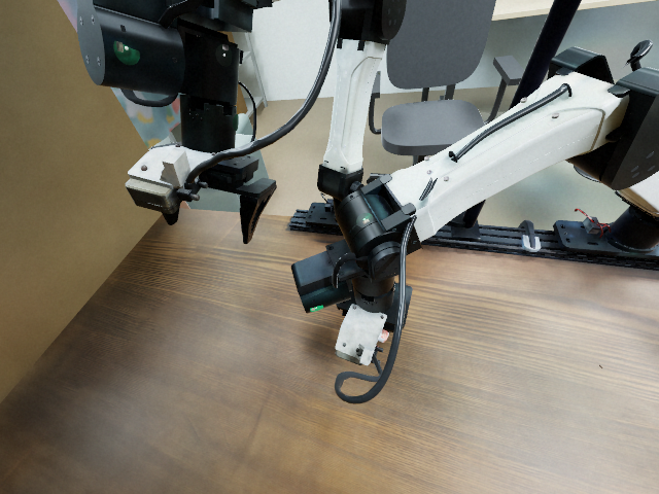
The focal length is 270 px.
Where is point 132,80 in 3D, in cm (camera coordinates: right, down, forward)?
(-15.8, -13.2, 20.2)

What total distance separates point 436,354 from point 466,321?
8.6 cm

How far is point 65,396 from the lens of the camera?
46.7 cm

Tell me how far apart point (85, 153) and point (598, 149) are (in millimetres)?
845

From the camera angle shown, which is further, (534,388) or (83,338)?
(83,338)

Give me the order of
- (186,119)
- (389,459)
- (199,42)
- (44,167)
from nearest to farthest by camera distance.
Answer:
(199,42), (186,119), (389,459), (44,167)

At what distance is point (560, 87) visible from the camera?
0.24m

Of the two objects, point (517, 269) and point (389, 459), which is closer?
point (389, 459)

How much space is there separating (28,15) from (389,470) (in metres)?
0.94

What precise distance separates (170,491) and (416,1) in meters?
1.86

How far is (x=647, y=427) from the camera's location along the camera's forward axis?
39.6 centimetres

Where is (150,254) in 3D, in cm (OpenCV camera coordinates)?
(-48.0, 2.1, 68.2)

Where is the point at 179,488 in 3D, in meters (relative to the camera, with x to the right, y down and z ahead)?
(-0.220, 0.352, 0.376)

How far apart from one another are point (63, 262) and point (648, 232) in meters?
1.09

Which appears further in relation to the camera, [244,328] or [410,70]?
[410,70]

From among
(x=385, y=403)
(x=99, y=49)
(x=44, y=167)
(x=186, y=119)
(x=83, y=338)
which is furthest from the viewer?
(x=83, y=338)

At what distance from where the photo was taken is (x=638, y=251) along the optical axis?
0.51 meters

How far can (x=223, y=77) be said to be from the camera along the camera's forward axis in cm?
25.1

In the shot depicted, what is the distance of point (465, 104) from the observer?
1.52m

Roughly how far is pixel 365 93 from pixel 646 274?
587 millimetres

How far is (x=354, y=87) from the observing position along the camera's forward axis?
0.43 m

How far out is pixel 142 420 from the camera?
43.5 cm

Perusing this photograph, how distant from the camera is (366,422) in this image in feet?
1.36
